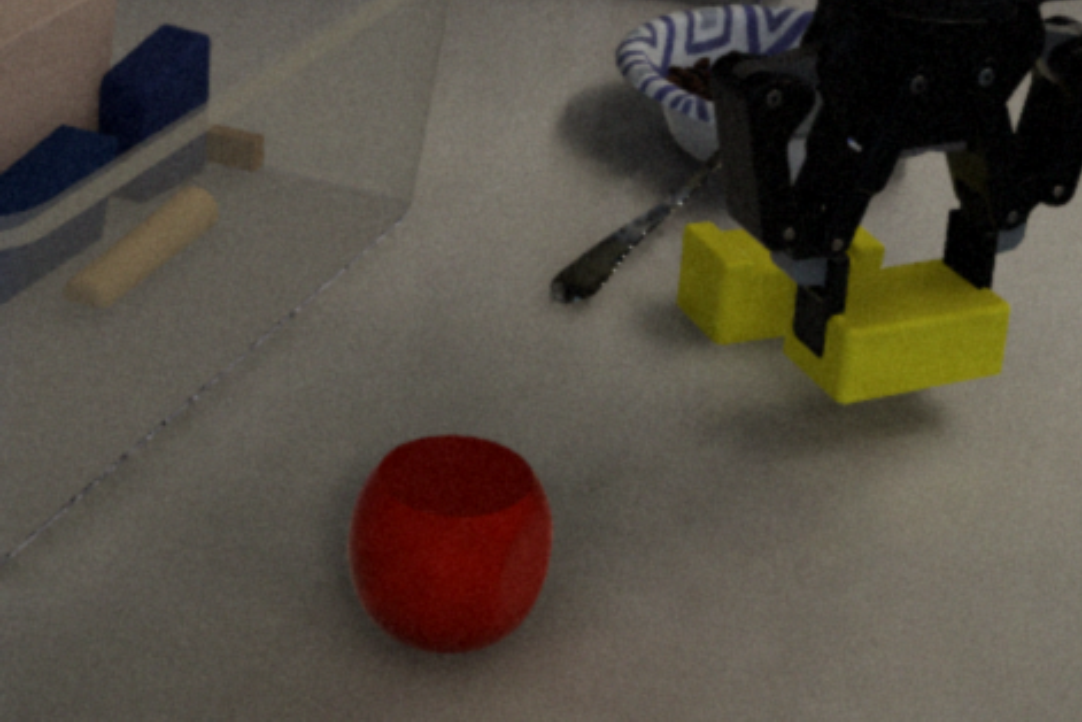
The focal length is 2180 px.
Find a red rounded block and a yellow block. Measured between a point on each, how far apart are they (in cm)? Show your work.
Red rounded block: at (469, 578), depth: about 57.2 cm
Yellow block: at (936, 327), depth: about 71.0 cm
Difference across the image: about 14.6 cm
Depth difference = 71.0 - 57.2 = 13.8 cm
Total distance = sqrt(difference across the image^2 + depth difference^2) = sqrt(14.6^2 + 13.8^2) = 20.1 cm
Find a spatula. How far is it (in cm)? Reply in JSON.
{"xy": [593, 267], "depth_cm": 79.4}
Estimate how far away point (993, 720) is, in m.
0.588
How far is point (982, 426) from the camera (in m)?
0.737
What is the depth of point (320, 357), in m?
0.730
